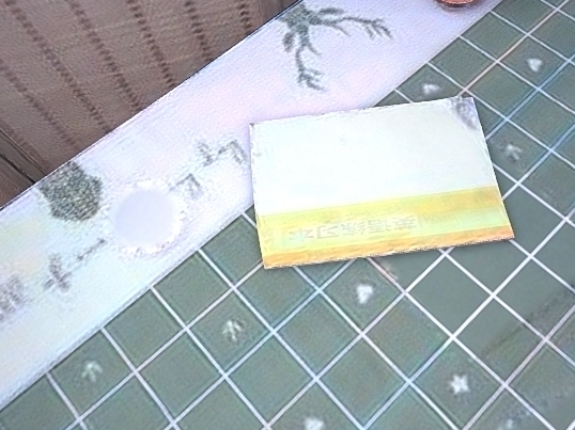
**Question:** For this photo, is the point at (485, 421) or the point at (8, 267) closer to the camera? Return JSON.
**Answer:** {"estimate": "point at (485, 421)"}

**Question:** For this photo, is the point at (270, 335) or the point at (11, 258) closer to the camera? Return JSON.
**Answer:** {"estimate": "point at (270, 335)"}

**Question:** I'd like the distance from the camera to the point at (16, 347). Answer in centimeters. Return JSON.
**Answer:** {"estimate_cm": 38.4}

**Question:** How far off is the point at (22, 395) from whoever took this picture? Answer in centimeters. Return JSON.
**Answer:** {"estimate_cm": 36.7}

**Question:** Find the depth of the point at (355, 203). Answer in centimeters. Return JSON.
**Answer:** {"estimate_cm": 39.8}

